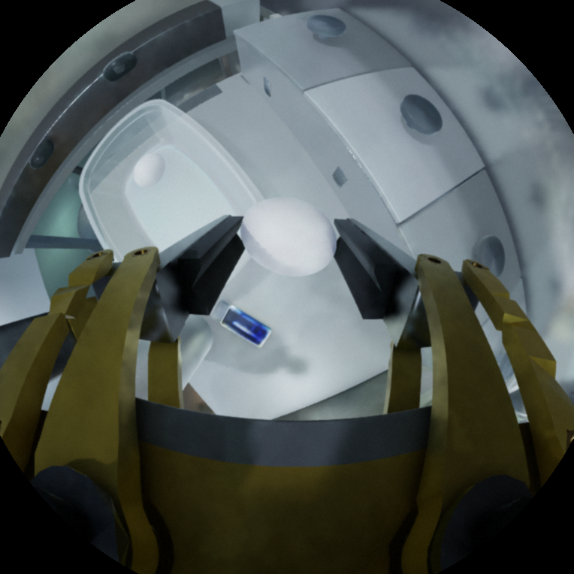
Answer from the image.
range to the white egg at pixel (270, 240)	4.0 inches
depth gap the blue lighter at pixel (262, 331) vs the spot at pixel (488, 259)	4.6 inches
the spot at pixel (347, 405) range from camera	9.9 inches
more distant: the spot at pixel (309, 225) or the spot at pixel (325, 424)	the spot at pixel (309, 225)
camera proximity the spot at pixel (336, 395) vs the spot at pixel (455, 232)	the spot at pixel (455, 232)
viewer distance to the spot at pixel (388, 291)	2.6 inches
